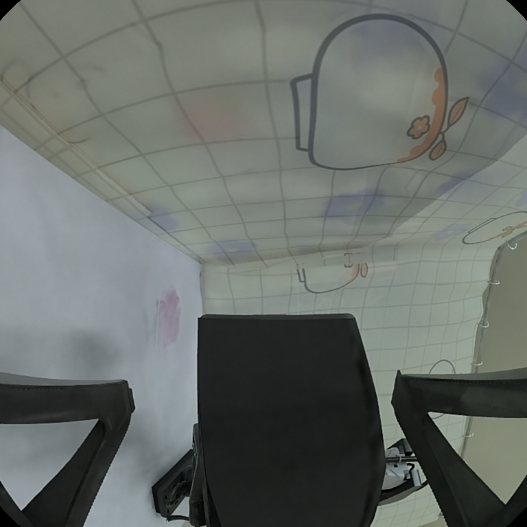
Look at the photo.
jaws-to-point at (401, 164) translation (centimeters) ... 17 right, 17 up, 19 forward
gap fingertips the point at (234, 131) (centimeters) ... 21
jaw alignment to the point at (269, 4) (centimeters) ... 0 right, 20 up
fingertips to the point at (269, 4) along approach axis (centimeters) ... 2
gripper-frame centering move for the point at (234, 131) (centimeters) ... 3 left, 17 up
